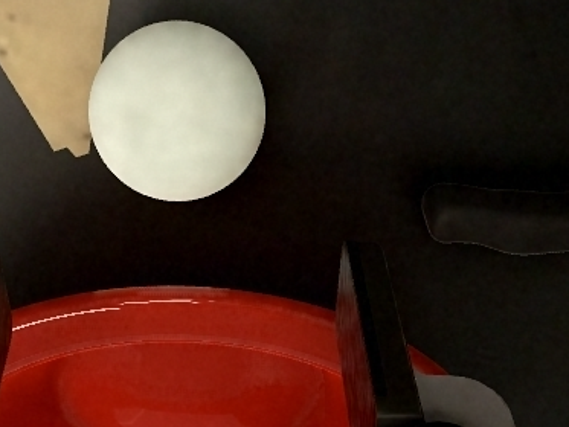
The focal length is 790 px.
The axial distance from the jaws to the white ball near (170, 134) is 31mm.
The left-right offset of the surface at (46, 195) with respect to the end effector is 39mm left.
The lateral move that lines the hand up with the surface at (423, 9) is 56mm right.
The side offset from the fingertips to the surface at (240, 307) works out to 13mm right.
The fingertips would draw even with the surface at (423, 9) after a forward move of 70mm.
